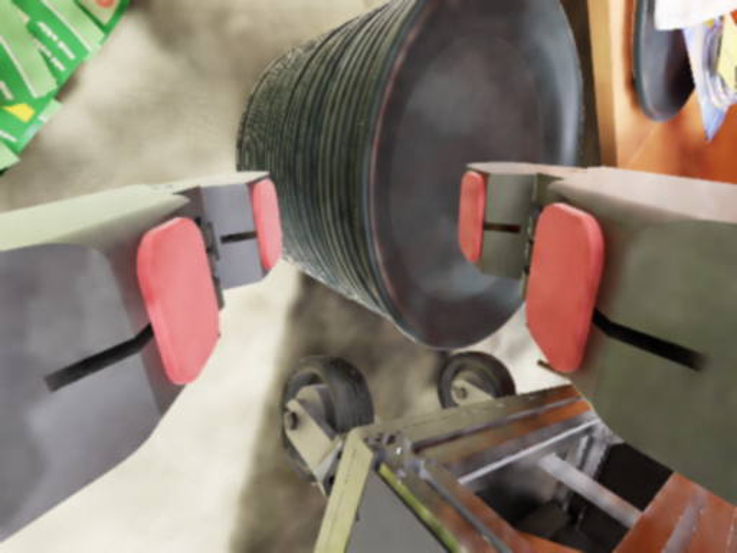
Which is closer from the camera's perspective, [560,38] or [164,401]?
[164,401]

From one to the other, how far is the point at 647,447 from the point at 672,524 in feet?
0.869

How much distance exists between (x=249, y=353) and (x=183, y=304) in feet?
1.223

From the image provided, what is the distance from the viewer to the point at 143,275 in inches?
2.49

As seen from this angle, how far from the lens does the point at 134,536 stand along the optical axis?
1.303ft

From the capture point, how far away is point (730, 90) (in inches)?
15.52

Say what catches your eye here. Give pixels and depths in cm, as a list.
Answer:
- black ridged cylinder (349, 77): 20.3 cm

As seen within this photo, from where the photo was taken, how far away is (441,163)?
23.4cm

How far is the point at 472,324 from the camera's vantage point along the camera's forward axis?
298mm

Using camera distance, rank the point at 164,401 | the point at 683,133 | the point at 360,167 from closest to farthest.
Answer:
the point at 164,401 < the point at 360,167 < the point at 683,133

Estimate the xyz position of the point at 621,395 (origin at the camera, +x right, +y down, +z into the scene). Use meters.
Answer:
(0.045, 0.021, 0.062)

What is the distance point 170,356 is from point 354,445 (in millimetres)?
191

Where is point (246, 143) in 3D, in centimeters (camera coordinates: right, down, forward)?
(-10.9, -11.9, 31.4)

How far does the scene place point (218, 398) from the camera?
16.27 inches

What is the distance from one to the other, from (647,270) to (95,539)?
1.761 ft

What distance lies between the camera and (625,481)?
52.8 cm

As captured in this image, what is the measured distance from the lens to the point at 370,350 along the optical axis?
1.804ft

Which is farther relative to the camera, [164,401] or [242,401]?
[242,401]
